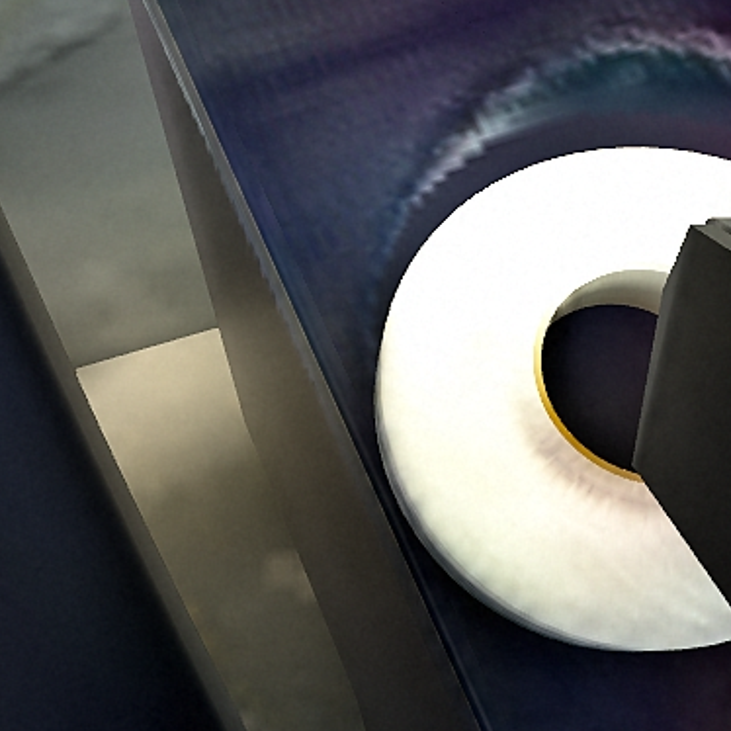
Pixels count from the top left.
camera depth of the spot at pixel [692, 667] ... 140 mm
forward gap from the jaw tips along the gripper's pointing direction to the spot at pixel [542, 85] ... 121 mm
the spot at pixel [692, 667] vertical alignment error from the tool axis, hand camera ... 76 mm down
the spot at pixel [692, 667] sideways correction ... 69 mm to the right
left/right shift for the spot at pixel [542, 85] ... 56 mm to the right
